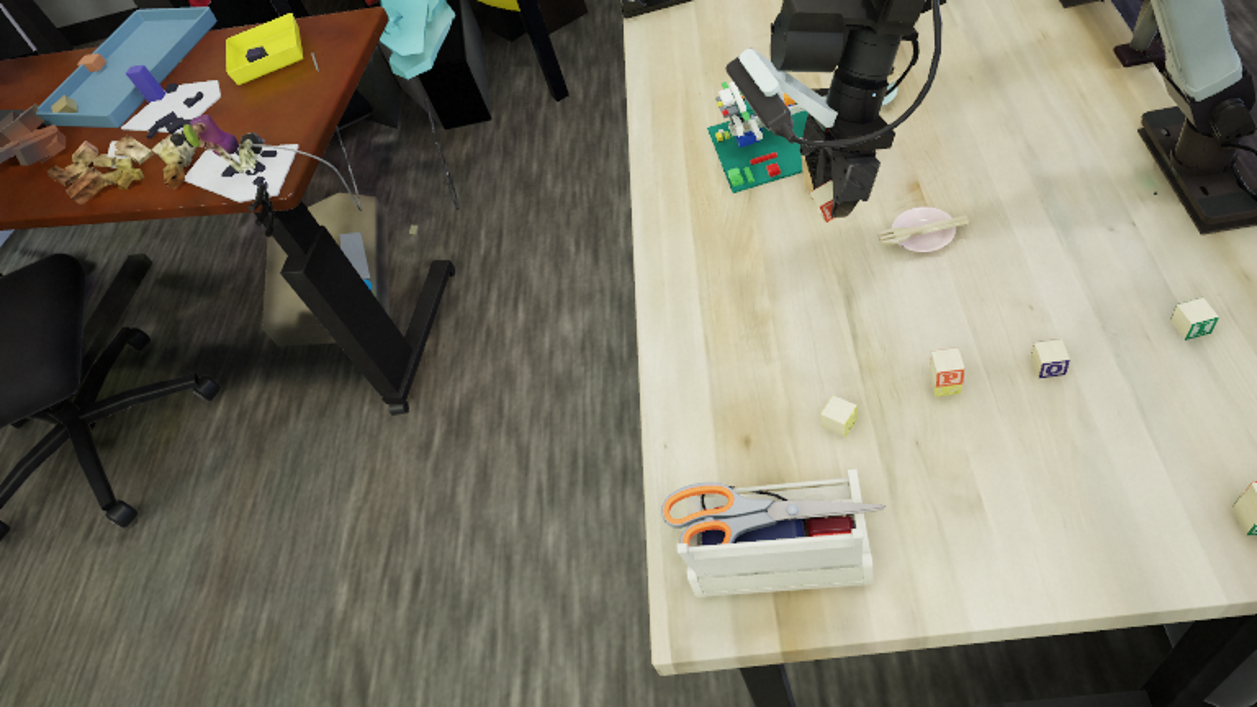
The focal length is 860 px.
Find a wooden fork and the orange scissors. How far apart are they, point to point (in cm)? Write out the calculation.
Wooden fork: pixel (894, 238), depth: about 112.0 cm
Orange scissors: pixel (742, 513), depth: about 88.6 cm
Offset in the image plane: about 38.8 cm
Depth offset = 112.0 - 88.6 = 23.4 cm
Straight-line distance = sqrt(offset in the image plane^2 + depth offset^2) = sqrt(38.8^2 + 23.4^2) = 45.3 cm
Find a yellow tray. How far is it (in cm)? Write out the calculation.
Pixel: (270, 53)
Edge pixels: (225, 64), (299, 34)
Apparent size = sqrt((299 - 225)^2 + (64 - 34)^2) = 80 px
Real size: about 18.0 cm
Distance = focal length * real size / apparent size = 860 * 18.0 / 80 = 193.5 cm
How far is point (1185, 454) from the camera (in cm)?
88.0
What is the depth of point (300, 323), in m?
2.449
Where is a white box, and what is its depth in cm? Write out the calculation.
Pixel: (820, 552)
Edge pixels: (687, 570), (868, 548)
Apparent size = sqrt((868 - 687)^2 + (570 - 548)^2) = 182 px
Real size: about 18.2 cm
Distance = focal length * real size / apparent size = 860 * 18.2 / 182 = 86.0 cm
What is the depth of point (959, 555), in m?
0.872
